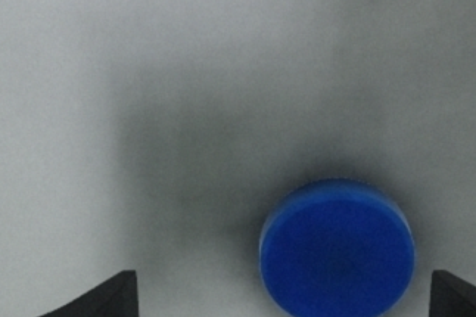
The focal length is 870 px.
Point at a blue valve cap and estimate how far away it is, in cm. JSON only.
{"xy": [339, 224], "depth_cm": 19.9}
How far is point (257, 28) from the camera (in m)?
0.193
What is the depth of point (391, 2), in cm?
19.1
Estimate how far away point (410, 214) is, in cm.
20.8
